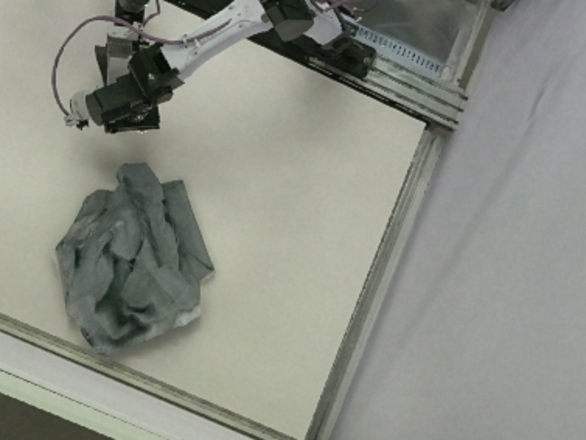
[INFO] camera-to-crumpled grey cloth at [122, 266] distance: 1.59 m
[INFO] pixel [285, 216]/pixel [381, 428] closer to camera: pixel [381, 428]
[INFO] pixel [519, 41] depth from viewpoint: 1.65 m
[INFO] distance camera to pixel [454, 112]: 1.85 m
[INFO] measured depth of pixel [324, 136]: 1.79 m
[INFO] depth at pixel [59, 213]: 1.67 m
